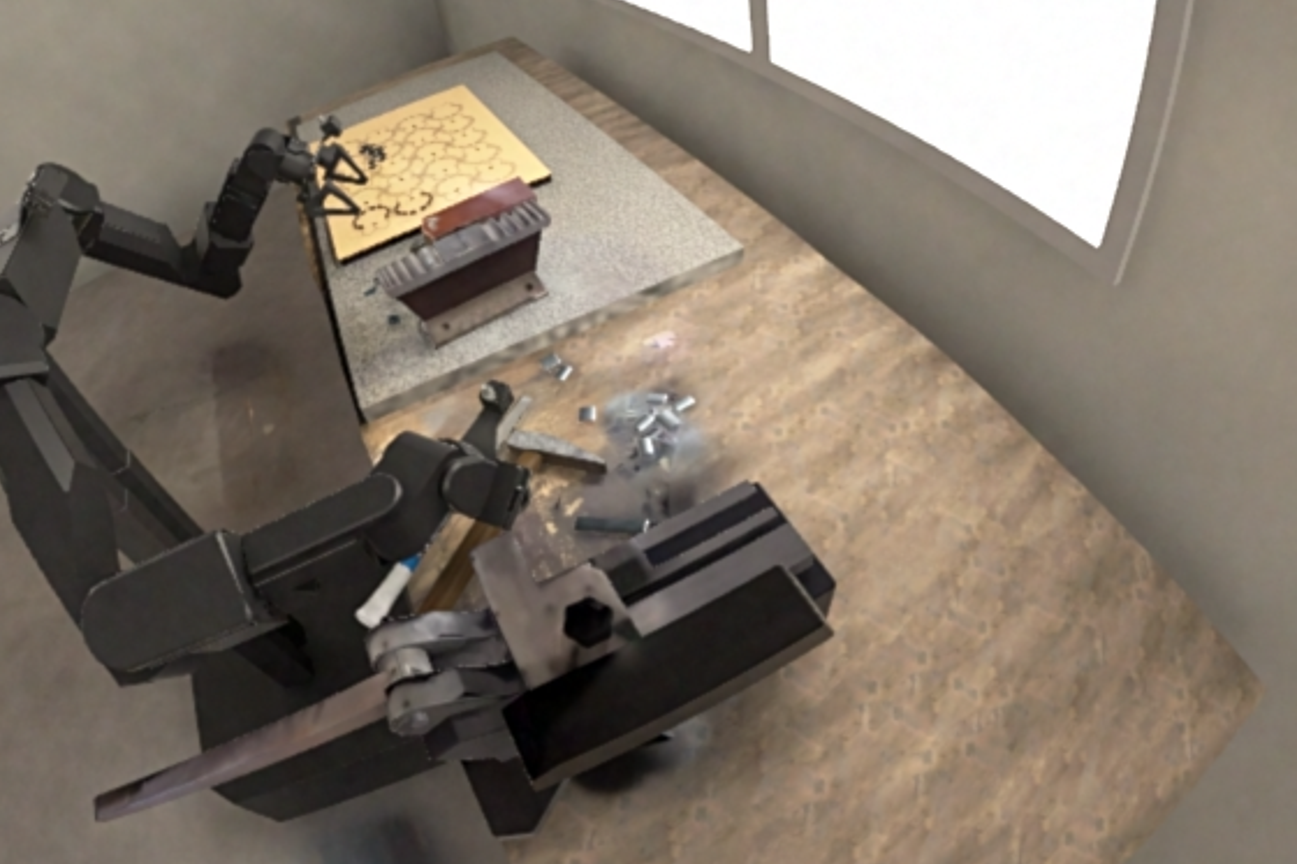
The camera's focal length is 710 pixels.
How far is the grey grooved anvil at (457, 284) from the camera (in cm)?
102.1
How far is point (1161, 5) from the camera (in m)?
0.44
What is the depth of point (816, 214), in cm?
120.7
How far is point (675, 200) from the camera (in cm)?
115.4
